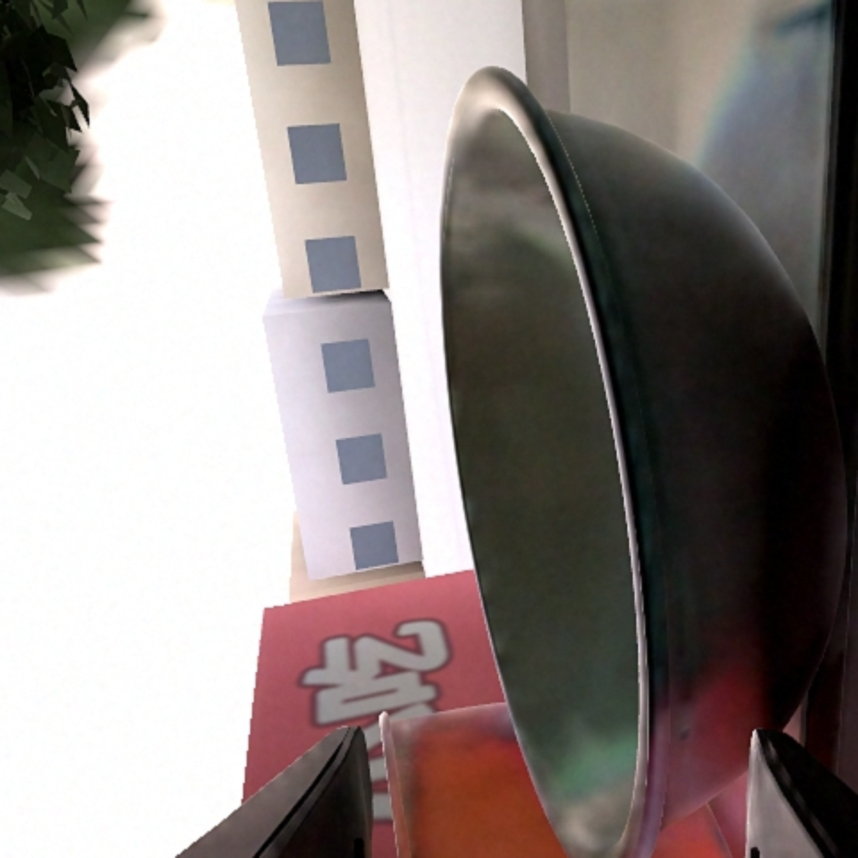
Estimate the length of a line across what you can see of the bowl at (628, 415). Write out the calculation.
Actual size ≈ 12.8 cm
Opposite edges: (601, 121), (699, 807)
Apparent size = √((699 − 601)² + (807 − 121)²) = 693 px
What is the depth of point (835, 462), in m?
0.144
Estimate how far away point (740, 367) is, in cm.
12.8
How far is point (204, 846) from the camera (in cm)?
6.6
